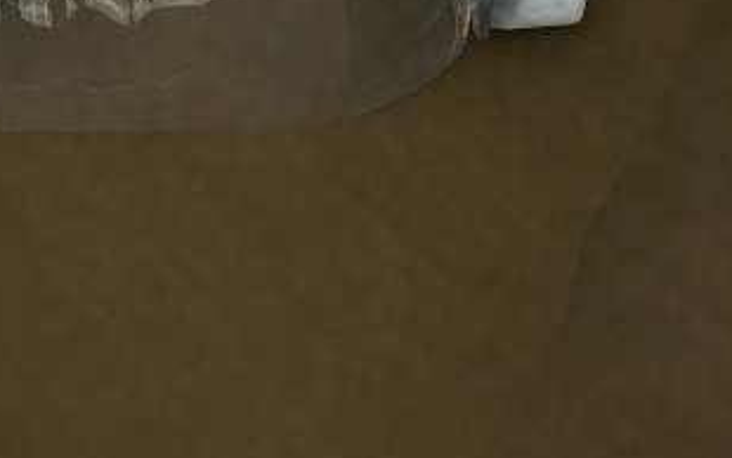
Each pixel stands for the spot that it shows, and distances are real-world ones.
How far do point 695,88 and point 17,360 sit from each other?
0.409ft

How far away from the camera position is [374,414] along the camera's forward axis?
0.637ft

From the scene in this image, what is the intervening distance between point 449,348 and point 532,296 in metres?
0.017

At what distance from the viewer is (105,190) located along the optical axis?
0.682 ft

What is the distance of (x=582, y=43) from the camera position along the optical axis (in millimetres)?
242

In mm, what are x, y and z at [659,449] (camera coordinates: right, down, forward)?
(42, 31, 196)

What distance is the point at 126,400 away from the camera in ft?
0.620

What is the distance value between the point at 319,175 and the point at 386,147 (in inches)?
0.51

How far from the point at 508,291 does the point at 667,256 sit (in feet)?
0.088

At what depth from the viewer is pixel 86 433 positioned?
18.6cm

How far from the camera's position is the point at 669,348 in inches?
8.10

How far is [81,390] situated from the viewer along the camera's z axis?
189 millimetres

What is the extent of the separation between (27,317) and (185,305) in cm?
2.3

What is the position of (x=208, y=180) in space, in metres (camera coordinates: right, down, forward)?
(-0.025, -0.008, 0.211)

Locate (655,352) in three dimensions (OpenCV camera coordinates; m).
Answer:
(0.043, 0.018, 0.205)

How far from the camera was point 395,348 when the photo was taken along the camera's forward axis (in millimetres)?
200

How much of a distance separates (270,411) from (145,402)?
0.018m

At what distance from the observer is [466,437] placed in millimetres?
195
